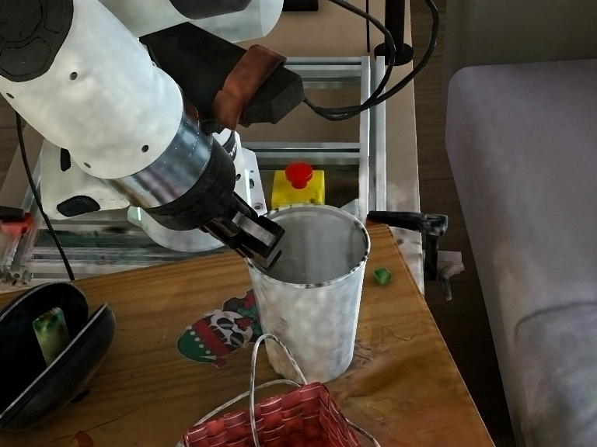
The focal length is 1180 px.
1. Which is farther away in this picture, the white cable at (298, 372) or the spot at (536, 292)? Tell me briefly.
Farther: the spot at (536, 292)
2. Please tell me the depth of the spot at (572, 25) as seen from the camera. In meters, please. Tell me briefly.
Around 2.55 m.
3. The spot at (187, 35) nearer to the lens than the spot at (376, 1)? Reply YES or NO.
YES
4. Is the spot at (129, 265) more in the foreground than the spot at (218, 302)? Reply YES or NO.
NO
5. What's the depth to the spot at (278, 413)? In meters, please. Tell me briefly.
Roughly 0.99 m.
